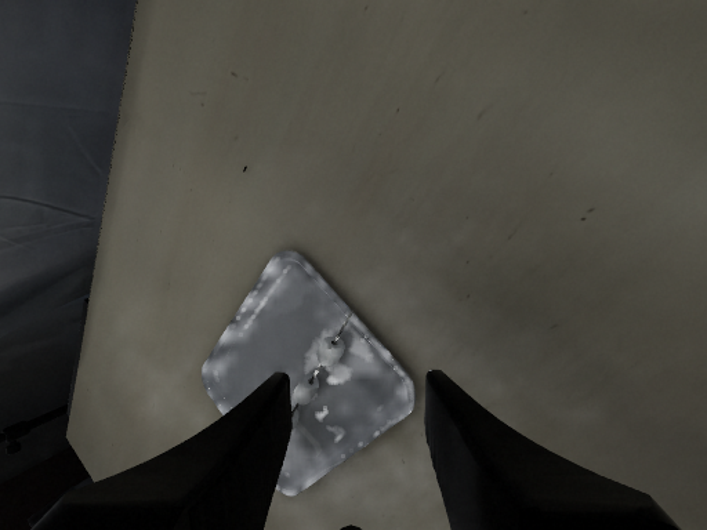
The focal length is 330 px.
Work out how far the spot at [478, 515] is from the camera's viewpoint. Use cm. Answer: about 6.5 cm
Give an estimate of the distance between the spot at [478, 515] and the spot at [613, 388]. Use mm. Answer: about 218 mm
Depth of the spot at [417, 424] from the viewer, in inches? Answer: about 11.9 in
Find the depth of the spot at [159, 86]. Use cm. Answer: about 38.9 cm
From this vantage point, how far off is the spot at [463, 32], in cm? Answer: about 22.5 cm
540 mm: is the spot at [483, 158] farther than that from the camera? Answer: no
